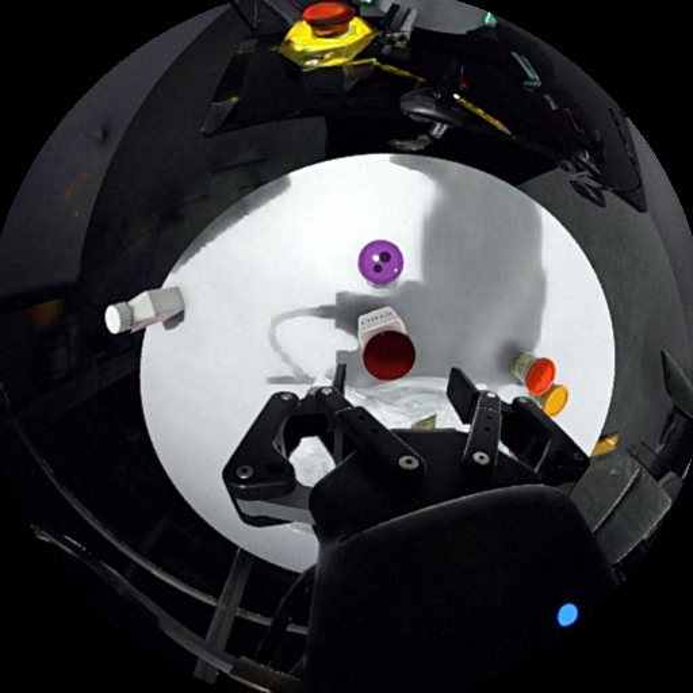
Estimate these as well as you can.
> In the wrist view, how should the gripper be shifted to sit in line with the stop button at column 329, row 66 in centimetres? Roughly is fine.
left by 5 centimetres, then up by 27 centimetres
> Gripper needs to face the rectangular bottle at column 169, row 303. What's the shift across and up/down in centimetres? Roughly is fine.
left by 27 centimetres, then up by 4 centimetres
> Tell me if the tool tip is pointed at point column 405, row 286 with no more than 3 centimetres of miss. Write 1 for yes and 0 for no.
0
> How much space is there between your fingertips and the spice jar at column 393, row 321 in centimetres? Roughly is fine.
6 centimetres
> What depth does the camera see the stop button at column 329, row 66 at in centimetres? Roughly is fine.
12 centimetres
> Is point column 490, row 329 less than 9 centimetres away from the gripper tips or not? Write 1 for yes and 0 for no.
0
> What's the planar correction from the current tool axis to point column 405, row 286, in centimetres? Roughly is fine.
right by 3 centimetres, then up by 5 centimetres
